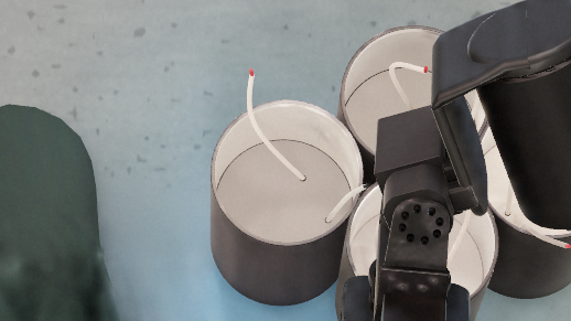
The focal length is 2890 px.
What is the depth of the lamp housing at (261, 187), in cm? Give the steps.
True size ≈ 10.0 cm
Endpoints: (210, 170), (349, 217)
Size in the image = √((349 - 210)² + (217 - 170)²) = 147 px
Distance from the camera = focal length · true size / size in the image = 2890 · 10.0 / 147 = 196.6 cm
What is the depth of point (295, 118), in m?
2.017
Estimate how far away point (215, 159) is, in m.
1.971
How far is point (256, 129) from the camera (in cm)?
198.3
